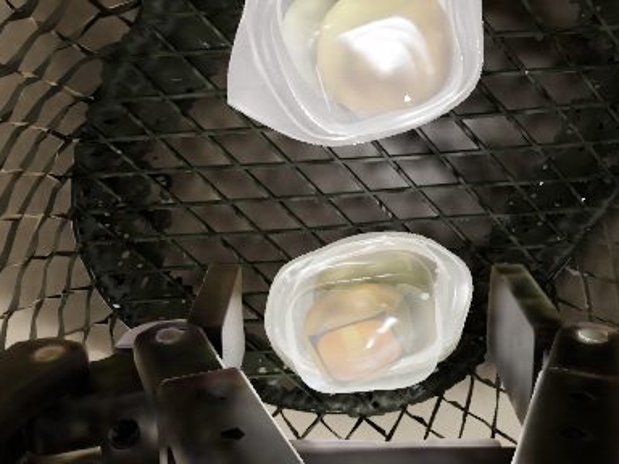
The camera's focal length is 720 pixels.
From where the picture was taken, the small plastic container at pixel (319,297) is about 14.6 cm away.
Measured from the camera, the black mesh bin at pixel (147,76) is 15.1 cm away.
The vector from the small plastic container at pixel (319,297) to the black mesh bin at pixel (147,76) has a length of 5.9 cm.
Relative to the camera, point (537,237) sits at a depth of 17.1 cm.
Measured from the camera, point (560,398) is 9.1 cm away.
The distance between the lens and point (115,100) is 15.3 cm.
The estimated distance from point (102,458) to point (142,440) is 0.7 cm.
